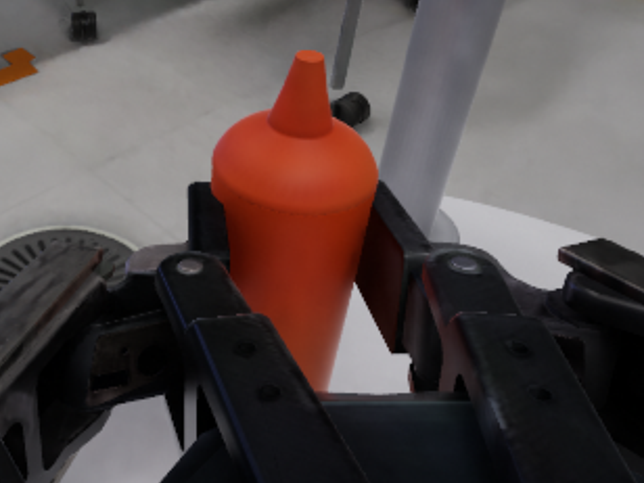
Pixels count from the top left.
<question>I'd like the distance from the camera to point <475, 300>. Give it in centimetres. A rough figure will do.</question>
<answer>In camera coordinates, point <475, 300> has a depth of 13 cm.</answer>
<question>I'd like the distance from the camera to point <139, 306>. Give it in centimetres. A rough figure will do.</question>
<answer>In camera coordinates, point <139, 306> has a depth of 12 cm.</answer>
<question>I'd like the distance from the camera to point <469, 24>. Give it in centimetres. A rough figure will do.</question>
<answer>In camera coordinates, point <469, 24> has a depth of 24 cm.</answer>
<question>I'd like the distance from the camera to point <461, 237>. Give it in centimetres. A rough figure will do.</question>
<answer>In camera coordinates, point <461, 237> has a depth of 32 cm.</answer>
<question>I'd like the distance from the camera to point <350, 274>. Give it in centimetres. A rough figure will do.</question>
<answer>In camera coordinates, point <350, 274> has a depth of 17 cm.</answer>
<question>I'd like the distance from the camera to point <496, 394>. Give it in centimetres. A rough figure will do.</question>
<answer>In camera coordinates, point <496, 394> has a depth of 10 cm.</answer>
